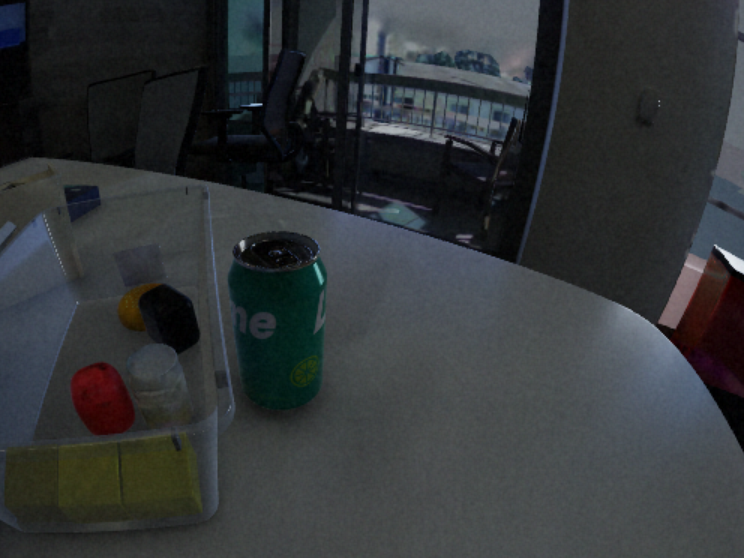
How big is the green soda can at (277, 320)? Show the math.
True size ≈ 12.5 cm
Edges: (277, 231), (277, 409)
Size in the image = 409 - 231 = 178 px
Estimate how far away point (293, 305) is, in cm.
22.3
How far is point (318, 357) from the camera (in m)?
0.265
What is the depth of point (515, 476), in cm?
23.3
